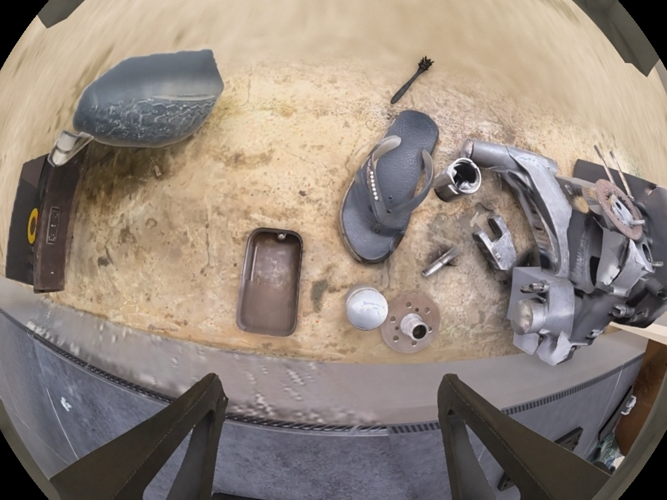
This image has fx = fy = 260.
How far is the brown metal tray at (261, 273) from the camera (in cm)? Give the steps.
Physical span ≈ 17.1 cm
Opposite edges: (264, 335), (276, 228)
Span in the image = √((276 − 264)² + (335 − 228)²) = 108 px
Depth = focal length × physical span ÷ span in the image = 260 × 17.1 ÷ 108 = 41.2 cm
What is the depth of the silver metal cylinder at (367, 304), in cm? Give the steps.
Physical span ≈ 5.7 cm
Opposite edges: (350, 322), (379, 292)
Span in the image = √((379 − 350)² + (322 − 292)²) = 42 px
Depth = focal length × physical span ÷ span in the image = 260 × 5.7 ÷ 42 = 35.3 cm
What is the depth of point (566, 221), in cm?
32.0
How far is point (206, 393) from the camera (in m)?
0.073
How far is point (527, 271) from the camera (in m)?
0.379
